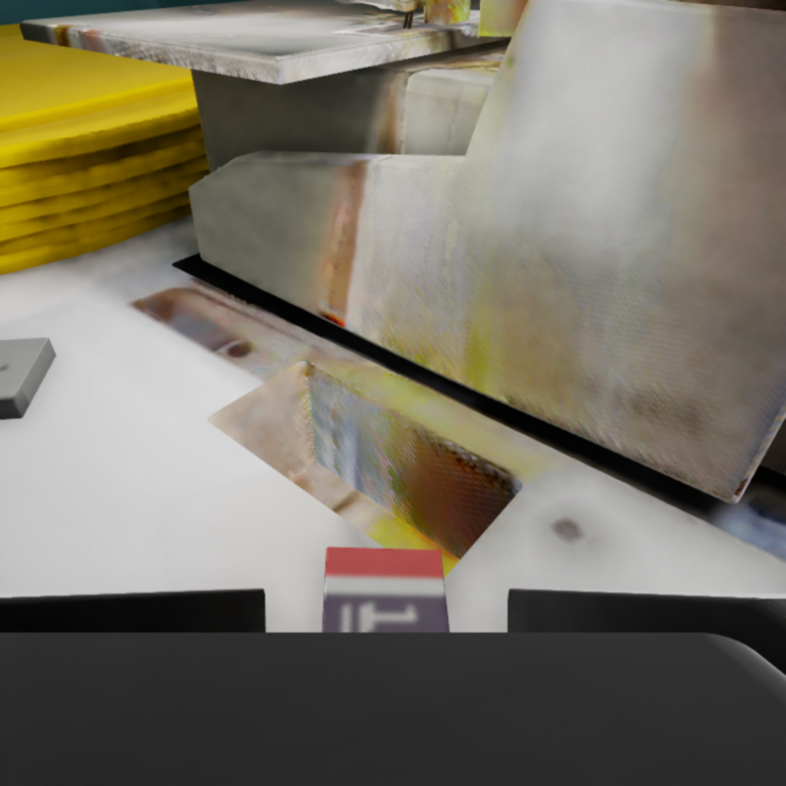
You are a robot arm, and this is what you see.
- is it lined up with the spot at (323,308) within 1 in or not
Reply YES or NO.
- NO
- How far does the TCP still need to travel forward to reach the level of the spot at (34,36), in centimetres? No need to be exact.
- 7 cm
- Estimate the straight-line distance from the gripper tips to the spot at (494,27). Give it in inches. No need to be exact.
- 6 in
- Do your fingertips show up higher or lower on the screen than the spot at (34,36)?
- lower
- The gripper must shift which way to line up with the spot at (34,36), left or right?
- left
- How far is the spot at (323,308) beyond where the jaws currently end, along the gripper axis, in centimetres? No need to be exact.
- 9 cm
